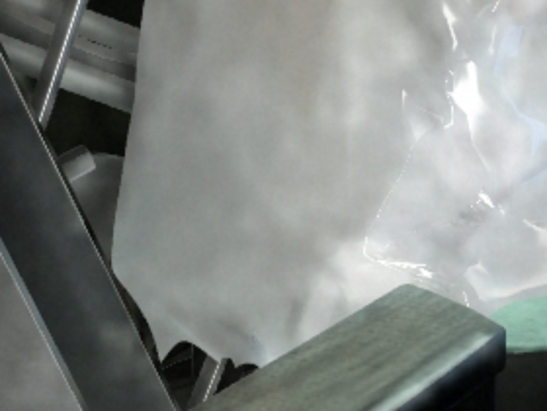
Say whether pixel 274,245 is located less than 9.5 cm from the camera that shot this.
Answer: no
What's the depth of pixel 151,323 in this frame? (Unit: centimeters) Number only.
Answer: 23.2
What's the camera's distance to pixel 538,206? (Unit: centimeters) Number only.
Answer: 20.7
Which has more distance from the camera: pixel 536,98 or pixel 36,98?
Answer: pixel 36,98
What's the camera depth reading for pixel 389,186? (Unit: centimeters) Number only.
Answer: 19.8
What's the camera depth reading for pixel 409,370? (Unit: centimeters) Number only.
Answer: 11.3
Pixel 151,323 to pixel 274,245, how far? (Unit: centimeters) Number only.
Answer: 3.5
